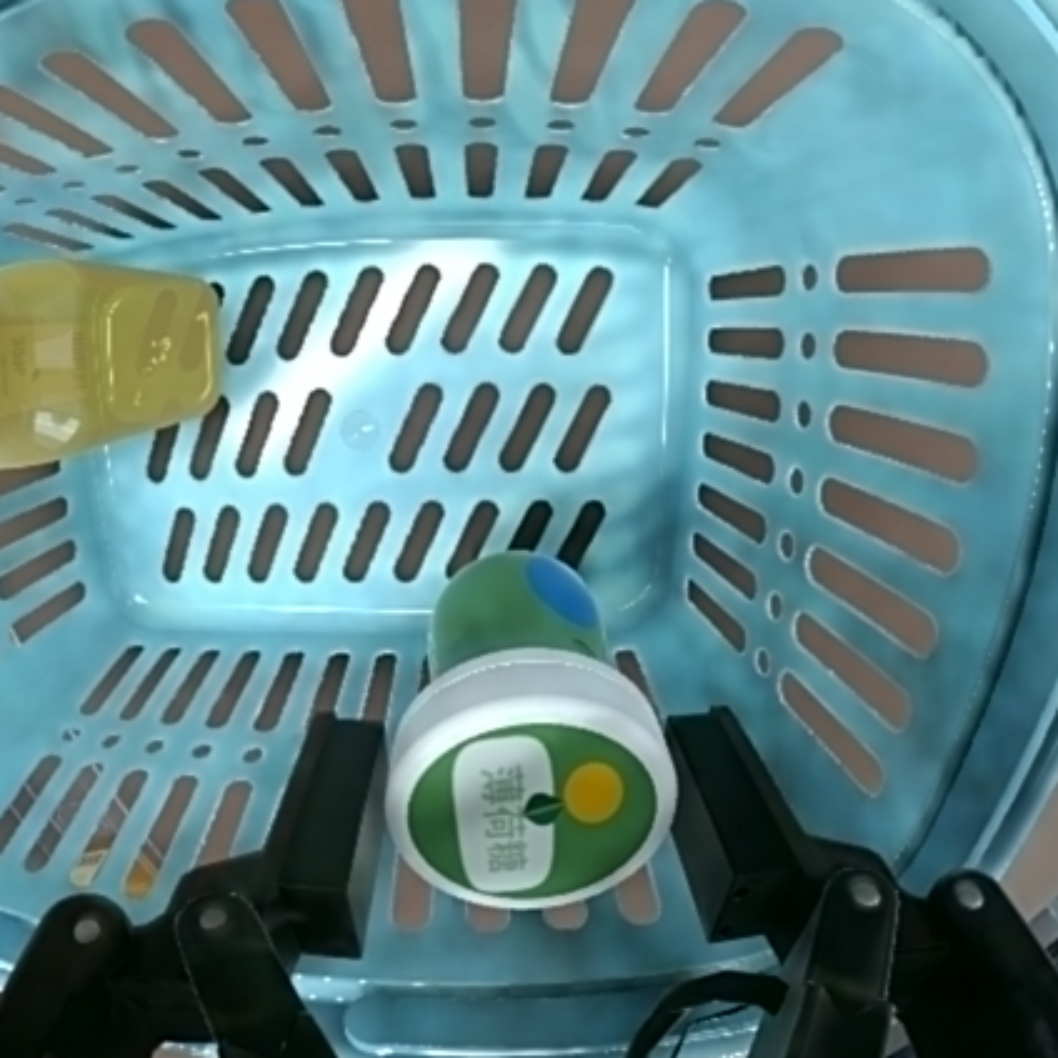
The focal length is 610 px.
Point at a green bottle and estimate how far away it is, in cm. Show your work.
Location: (523, 666)
Edge pixels: (415, 700), (674, 779)
Apparent span = √((674 − 415)² + (779 − 700)²) = 271 px
True span ≈ 4.9 cm
Depth = focal length × true span ÷ apparent span = 610 × 4.9 ÷ 271 = 11.0 cm
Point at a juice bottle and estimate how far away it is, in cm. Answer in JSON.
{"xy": [153, 338], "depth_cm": 16.5}
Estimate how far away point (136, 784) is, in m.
0.30
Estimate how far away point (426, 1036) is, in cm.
10.5
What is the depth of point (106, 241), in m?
0.18
